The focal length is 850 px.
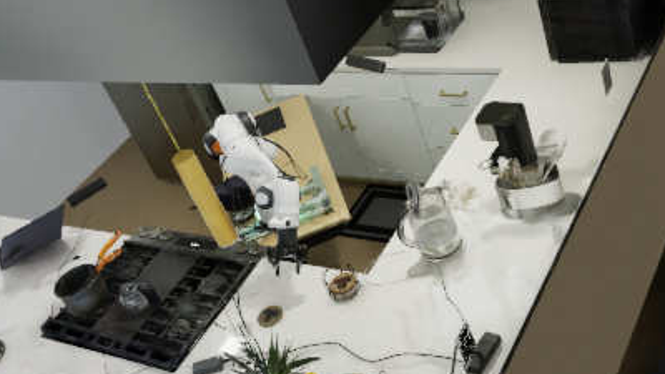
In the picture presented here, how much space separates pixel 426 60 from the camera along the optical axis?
4.171m

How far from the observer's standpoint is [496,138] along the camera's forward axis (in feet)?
10.376

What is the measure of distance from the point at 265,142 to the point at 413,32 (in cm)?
124.0

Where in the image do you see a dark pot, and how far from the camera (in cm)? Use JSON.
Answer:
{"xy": [70, 286], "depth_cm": 349.6}

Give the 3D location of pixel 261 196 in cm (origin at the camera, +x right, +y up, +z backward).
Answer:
(-25.3, -3.6, -304.2)

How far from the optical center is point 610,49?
3574mm

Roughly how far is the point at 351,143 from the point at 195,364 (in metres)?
2.110

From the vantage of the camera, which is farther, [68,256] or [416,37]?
[416,37]

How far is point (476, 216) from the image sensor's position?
10.322ft

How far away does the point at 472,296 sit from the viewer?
2.840m

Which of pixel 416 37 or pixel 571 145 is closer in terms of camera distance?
pixel 571 145

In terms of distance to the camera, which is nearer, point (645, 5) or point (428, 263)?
point (428, 263)

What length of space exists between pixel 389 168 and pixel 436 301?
1982 millimetres

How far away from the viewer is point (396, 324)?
2.857 meters

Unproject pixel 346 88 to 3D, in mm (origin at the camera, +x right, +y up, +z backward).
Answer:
(76, 525, -4538)

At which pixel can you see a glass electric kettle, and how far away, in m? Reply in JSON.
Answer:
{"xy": [423, 211], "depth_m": 2.909}

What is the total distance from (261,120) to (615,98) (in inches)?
76.92

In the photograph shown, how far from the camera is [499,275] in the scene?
287.6cm

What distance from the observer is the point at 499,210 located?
313.1 cm

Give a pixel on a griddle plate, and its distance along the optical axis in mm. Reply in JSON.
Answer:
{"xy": [123, 321], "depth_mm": 3324}
